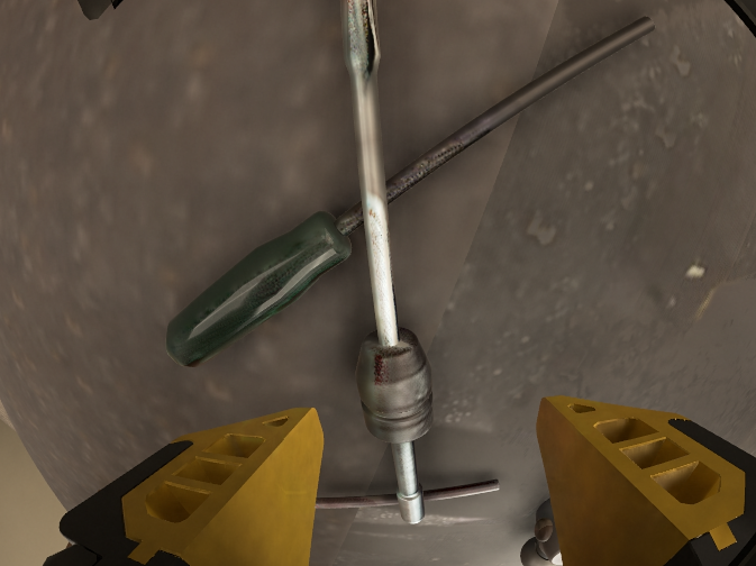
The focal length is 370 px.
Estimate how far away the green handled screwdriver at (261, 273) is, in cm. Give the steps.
Actual span ~ 1.7 cm
Endpoints: (247, 253), (286, 307)
Apparent span = sqrt((286 - 247)**2 + (307 - 253)**2) = 67 px
Distance = focal length * actual span / apparent span = 370 * 1.7 / 67 = 9.4 cm
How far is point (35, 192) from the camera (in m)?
0.084
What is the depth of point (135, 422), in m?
0.129
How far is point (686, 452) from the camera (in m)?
0.048
